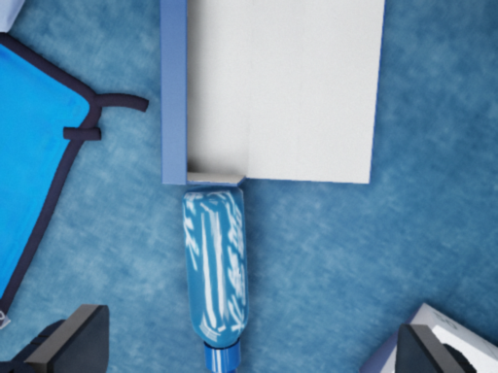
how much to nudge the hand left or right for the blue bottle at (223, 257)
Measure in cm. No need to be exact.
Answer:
left 2
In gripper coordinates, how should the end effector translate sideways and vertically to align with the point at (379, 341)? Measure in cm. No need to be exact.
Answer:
right 9, then down 10
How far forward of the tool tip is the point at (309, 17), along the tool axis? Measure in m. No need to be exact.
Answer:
0.18
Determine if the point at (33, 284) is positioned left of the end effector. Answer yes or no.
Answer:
Yes.
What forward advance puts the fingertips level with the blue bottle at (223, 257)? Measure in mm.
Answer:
162
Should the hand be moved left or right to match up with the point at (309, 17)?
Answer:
right
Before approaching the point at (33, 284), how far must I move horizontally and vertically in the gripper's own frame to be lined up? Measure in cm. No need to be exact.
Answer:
left 18, then down 6
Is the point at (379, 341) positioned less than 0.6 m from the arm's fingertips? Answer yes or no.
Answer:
Yes.
